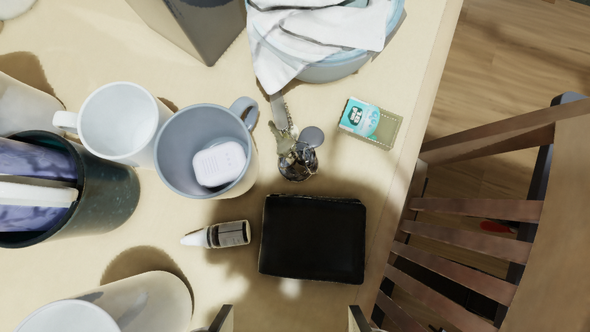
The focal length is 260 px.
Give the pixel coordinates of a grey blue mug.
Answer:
(218, 124)

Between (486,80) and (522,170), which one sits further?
(486,80)

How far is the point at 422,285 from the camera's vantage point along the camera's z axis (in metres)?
0.361

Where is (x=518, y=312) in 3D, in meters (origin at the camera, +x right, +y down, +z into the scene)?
(0.200, 0.131, 0.231)

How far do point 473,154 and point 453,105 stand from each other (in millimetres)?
880

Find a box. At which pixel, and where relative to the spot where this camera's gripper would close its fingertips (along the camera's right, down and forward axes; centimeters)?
(364,119), offset (8.6, -16.1, 12.5)

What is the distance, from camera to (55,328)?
0.206m

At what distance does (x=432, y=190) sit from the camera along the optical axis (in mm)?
1076

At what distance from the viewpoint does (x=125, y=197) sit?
11.17 inches

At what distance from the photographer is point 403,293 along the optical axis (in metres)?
1.007

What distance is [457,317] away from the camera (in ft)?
0.933

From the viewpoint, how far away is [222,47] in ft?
1.087

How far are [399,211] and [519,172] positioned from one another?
112.8 centimetres

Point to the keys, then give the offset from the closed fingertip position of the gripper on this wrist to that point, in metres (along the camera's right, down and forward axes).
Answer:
(287, 145), offset (-0.006, -0.130, 0.127)

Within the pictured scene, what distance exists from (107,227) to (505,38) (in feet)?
5.335

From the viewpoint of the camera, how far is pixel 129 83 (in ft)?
0.812

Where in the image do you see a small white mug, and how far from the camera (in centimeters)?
(108, 117), 27.4 centimeters

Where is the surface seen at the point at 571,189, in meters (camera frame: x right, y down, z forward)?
(0.254, 0.021, 0.238)

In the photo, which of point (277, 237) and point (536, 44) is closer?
point (277, 237)

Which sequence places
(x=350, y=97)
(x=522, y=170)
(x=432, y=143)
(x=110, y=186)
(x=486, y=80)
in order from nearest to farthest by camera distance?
(x=110, y=186)
(x=350, y=97)
(x=432, y=143)
(x=522, y=170)
(x=486, y=80)

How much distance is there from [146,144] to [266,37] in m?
0.152
